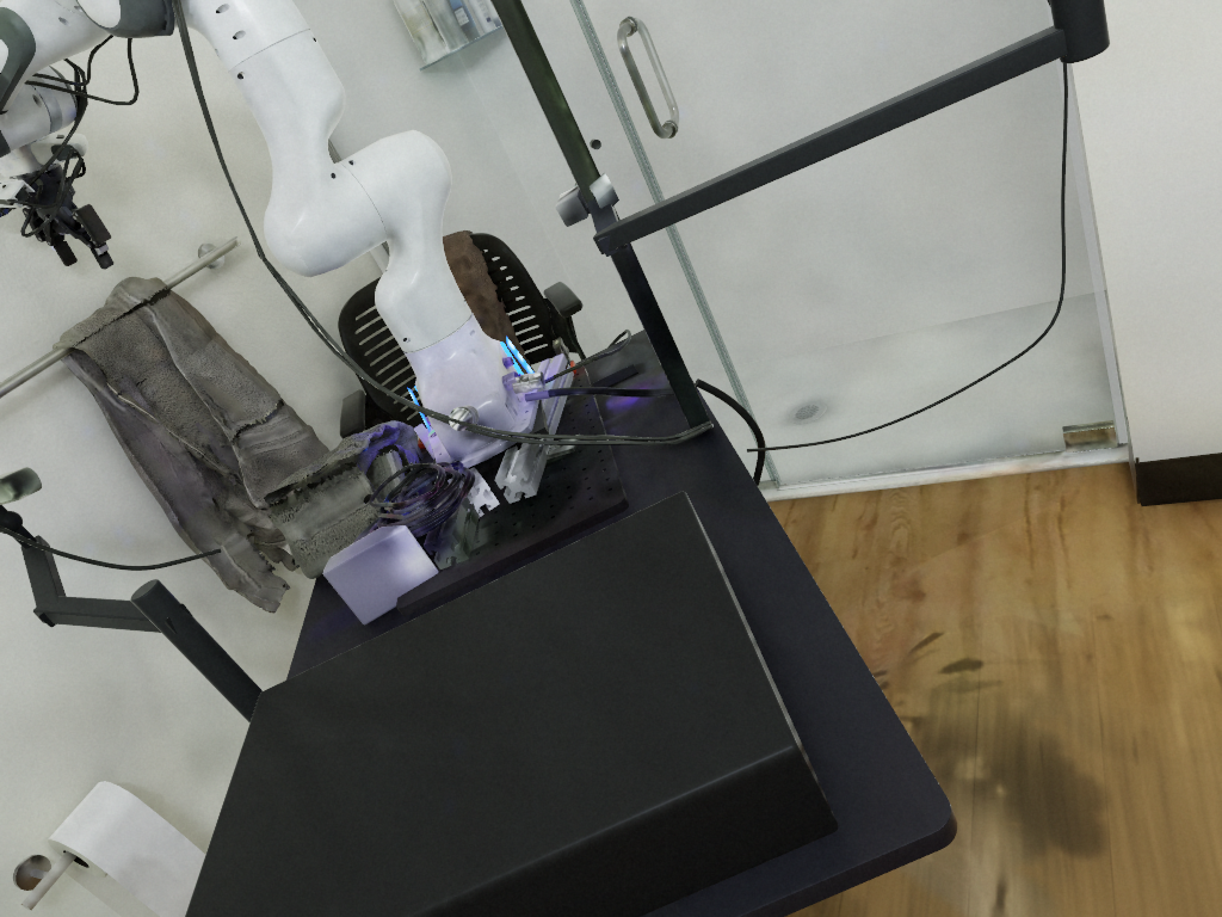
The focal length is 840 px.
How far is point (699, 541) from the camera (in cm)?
70.7
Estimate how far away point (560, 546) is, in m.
0.97
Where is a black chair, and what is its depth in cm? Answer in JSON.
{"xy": [557, 301], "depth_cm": 183.1}
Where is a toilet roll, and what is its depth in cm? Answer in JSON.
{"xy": [123, 828], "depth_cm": 132.8}
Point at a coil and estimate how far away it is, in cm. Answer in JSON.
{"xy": [424, 473], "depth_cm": 108.9}
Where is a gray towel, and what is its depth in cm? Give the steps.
Pixel: (162, 370)
Endpoints: (149, 490), (266, 381)
Size in the image = √((266 - 149)² + (490 - 381)²) = 160 px
True size ≈ 29.6 cm
Distance from the camera = focal length · true size / size in the image = 840 · 29.6 / 160 = 155.4 cm
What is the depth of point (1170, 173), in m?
1.28
